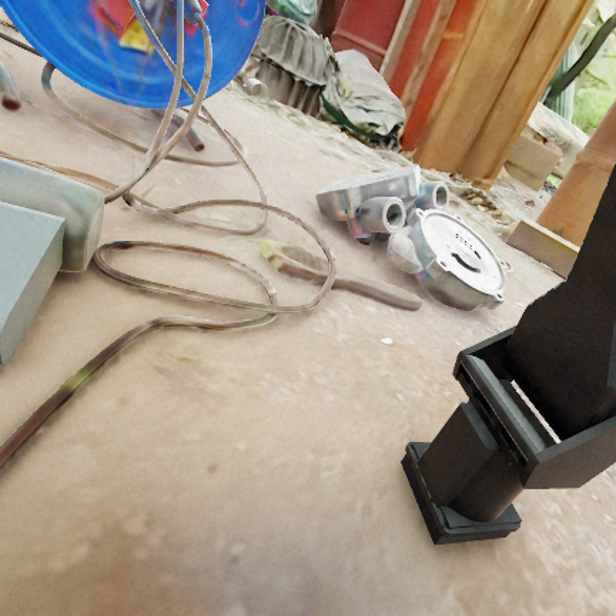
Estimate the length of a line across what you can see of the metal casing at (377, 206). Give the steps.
True span ≈ 20.0 cm
Edge pixels: (325, 216), (448, 195)
Span in pixels = √((448 − 325)² + (216 − 195)²) = 125 px
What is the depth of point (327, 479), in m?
0.256
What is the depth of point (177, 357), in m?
0.287
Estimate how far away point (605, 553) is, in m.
0.306
